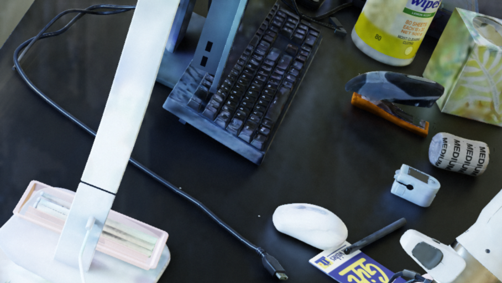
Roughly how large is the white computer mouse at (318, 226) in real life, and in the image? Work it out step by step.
Real size ≈ 9.7 cm
Edges: (276, 208), (346, 239)
Size in the image = sqrt((346 - 276)^2 + (239 - 208)^2) = 77 px
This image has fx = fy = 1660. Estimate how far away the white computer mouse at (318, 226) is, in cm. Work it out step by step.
Distance from the camera = focal length * real size / size in the image = 1660 * 9.7 / 77 = 209.1 cm
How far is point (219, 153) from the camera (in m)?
2.218
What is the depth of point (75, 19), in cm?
229.9
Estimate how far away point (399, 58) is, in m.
2.650
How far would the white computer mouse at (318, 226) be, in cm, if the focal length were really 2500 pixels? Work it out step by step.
Distance from the camera = focal length * real size / size in the image = 2500 * 9.7 / 77 = 314.9 cm
